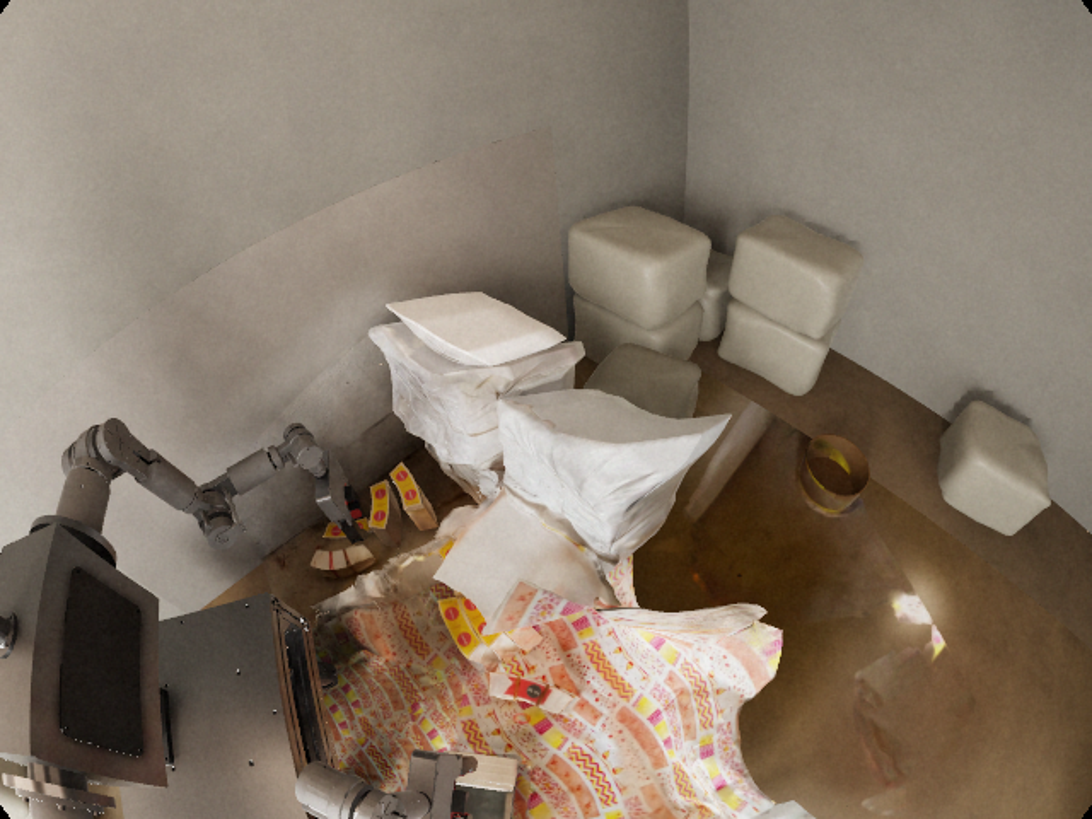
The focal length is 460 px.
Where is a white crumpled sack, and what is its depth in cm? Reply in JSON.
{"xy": [603, 446], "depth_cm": 96.1}
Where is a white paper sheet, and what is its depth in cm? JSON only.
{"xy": [538, 575], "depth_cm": 103.3}
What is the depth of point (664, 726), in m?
0.890
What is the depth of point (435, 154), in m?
1.049
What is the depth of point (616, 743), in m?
0.879
